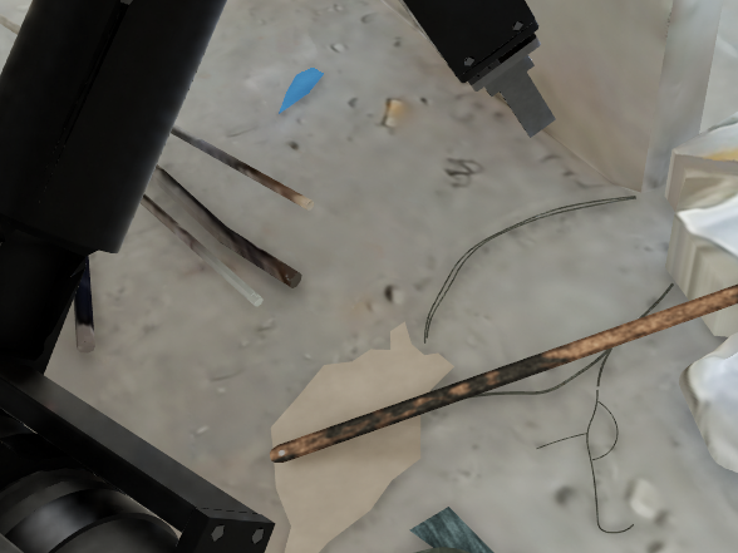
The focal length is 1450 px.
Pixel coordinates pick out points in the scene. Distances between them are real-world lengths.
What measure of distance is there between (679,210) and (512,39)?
0.29 m

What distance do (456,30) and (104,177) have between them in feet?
0.66

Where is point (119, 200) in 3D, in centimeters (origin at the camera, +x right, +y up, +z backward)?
(-8.6, 2.6, -49.9)

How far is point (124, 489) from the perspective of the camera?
0.45 meters

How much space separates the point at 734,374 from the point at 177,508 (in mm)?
481

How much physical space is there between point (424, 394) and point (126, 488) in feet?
1.39

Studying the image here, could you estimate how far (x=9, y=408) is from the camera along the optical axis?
1.575 feet

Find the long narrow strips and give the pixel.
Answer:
(198, 142)

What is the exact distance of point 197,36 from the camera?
1.638 ft

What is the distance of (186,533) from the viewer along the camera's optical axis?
0.43 metres

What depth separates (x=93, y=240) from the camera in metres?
0.50

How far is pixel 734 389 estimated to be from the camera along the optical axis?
2.706ft

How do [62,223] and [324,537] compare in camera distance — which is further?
[324,537]

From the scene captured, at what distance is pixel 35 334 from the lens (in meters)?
0.53

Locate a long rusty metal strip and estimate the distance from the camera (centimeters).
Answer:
(712, 301), 85.0 centimeters

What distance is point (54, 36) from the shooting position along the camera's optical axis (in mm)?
483

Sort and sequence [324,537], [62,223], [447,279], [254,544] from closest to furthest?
[254,544], [62,223], [324,537], [447,279]

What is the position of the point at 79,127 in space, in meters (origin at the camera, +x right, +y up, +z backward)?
(-0.097, 0.050, -0.483)

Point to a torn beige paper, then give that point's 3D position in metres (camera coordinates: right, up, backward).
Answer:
(329, 507), at (-0.023, -0.132, -0.831)

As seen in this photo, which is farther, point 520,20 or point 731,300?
point 731,300
